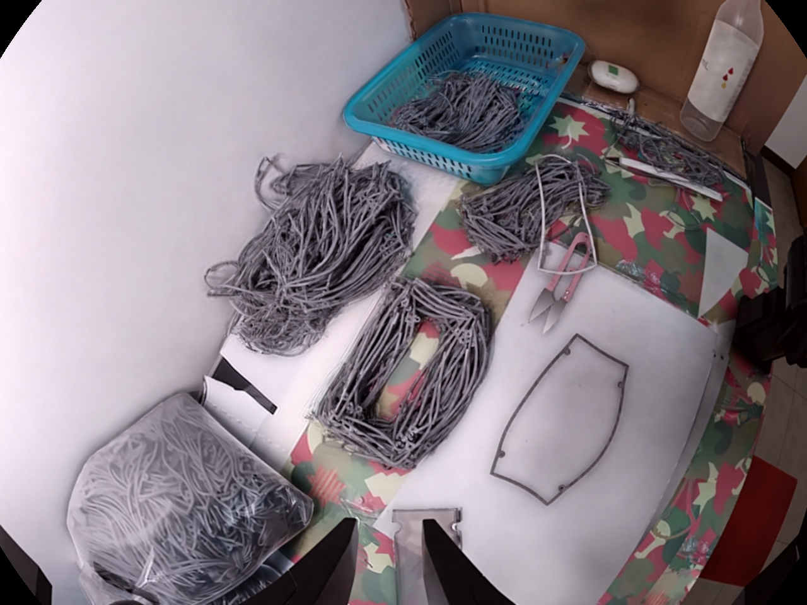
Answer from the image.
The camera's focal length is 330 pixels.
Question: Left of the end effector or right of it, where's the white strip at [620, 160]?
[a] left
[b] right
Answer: [b] right

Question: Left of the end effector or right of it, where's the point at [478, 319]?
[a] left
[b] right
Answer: [b] right

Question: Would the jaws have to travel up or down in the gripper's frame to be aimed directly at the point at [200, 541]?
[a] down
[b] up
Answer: [a] down

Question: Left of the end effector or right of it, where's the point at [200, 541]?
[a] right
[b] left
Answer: [b] left

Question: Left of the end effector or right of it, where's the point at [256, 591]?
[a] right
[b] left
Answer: [b] left

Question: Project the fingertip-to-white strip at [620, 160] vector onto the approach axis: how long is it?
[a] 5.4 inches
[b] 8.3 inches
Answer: [b] 8.3 inches

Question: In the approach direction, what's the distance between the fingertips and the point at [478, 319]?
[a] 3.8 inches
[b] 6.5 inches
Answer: [b] 6.5 inches

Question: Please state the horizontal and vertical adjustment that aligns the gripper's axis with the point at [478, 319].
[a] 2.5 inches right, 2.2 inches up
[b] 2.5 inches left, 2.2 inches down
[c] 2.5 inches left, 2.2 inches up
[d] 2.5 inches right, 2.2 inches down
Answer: [a] 2.5 inches right, 2.2 inches up

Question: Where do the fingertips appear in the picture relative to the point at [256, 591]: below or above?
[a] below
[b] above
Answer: [b] above

